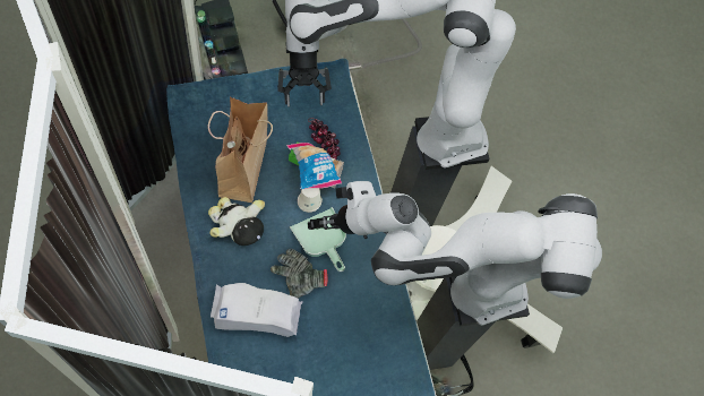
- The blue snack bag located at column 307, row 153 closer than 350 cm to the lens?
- Yes
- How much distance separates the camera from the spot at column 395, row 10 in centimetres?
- 191 cm
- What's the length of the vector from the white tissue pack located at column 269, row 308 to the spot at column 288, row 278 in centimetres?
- 16 cm
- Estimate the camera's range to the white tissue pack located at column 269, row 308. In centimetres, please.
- 214 cm
